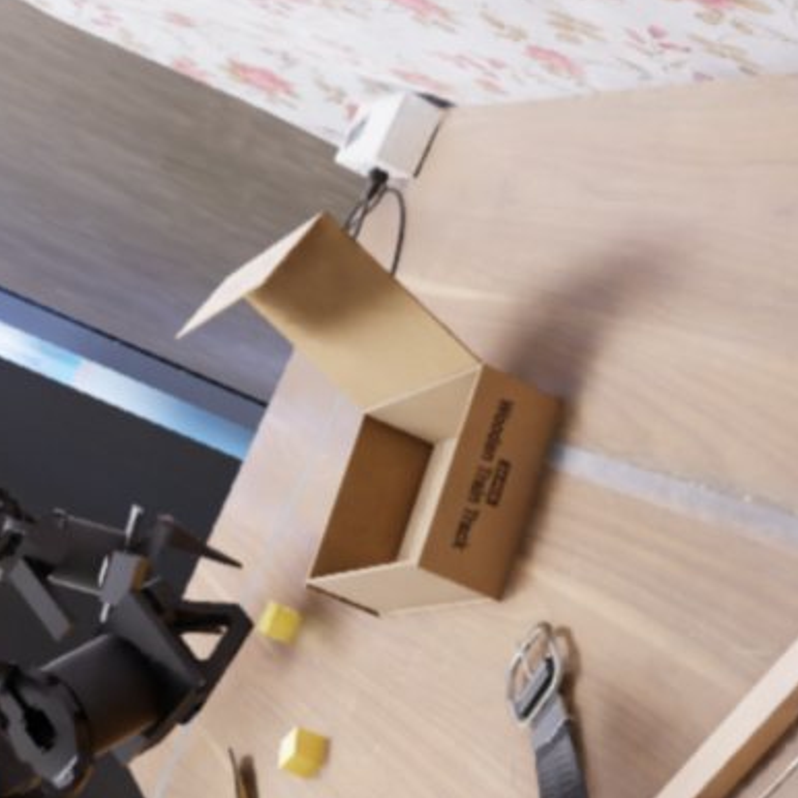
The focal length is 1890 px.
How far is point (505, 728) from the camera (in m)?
1.175
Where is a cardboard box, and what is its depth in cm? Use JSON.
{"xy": [410, 540], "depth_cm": 144.1}
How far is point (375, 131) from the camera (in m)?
1.821
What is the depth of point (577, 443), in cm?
123.9
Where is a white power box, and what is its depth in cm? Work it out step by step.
Pixel: (404, 127)
Opposite edges: (376, 167), (410, 93)
Size in the image = √((410 - 376)² + (167 - 93)²) = 81 px
True size ≈ 7.6 cm
Distance = focal length × true size / size in the image = 1890 × 7.6 / 81 = 177.3 cm
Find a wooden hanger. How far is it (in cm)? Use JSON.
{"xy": [697, 780], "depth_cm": 92.6}
